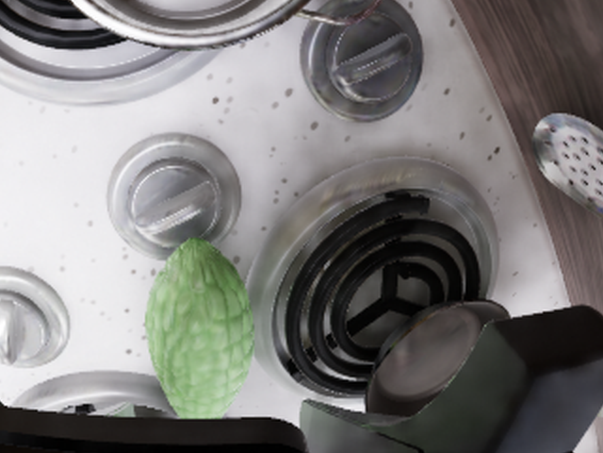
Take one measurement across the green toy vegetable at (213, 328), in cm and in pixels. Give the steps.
Actual size ~ 4.0 cm
Opposite edges: (145, 328), (254, 328)
Apparent size = 254 - 145 = 109 px
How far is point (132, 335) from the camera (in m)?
0.194
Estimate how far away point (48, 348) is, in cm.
18.3
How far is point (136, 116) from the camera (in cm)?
17.0
